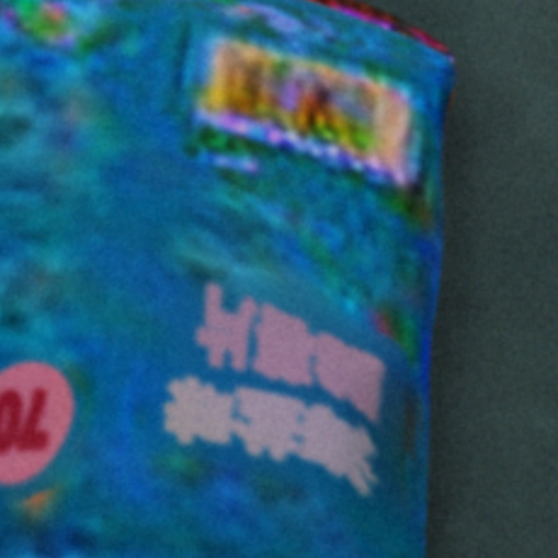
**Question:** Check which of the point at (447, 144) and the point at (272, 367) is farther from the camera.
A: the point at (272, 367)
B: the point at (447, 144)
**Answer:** B

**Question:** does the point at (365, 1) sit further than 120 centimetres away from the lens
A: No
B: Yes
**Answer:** A

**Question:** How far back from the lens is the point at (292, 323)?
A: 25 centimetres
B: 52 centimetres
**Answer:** B

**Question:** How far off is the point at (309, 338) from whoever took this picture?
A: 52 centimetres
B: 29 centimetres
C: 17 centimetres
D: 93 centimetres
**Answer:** A

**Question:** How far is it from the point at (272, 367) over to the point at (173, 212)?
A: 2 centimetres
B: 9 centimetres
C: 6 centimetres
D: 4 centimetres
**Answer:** D

